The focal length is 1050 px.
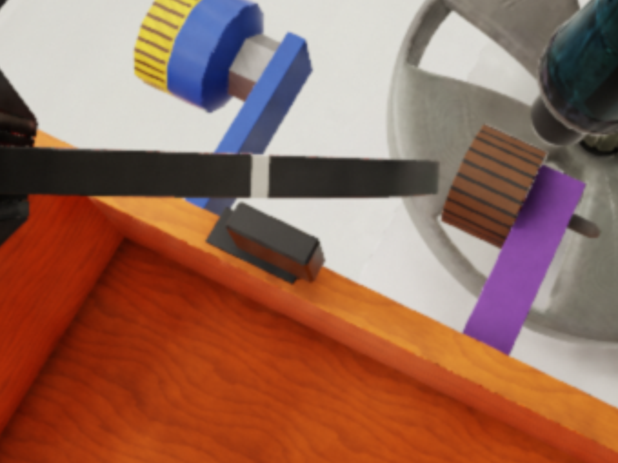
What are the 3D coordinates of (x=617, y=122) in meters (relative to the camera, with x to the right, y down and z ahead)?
(0.131, -0.046, 0.434)

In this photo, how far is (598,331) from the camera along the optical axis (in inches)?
24.92

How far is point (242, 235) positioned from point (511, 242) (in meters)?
0.097

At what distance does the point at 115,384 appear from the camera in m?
0.490

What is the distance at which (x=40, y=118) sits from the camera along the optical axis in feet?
4.027

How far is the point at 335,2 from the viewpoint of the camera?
1253 mm

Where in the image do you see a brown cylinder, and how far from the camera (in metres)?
(498, 189), 0.370 metres

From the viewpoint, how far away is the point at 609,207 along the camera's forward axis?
2.153 ft

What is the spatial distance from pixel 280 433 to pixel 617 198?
29.9 centimetres

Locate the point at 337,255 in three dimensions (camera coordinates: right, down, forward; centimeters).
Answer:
(3.1, 2.5, 114.6)

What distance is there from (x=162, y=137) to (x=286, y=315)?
2.460 ft

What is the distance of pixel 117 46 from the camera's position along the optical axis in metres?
1.250

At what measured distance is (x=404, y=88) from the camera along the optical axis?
26.16 inches

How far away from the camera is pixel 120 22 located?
1261 mm

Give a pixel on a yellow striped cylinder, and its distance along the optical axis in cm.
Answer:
(177,51), 39.9 cm
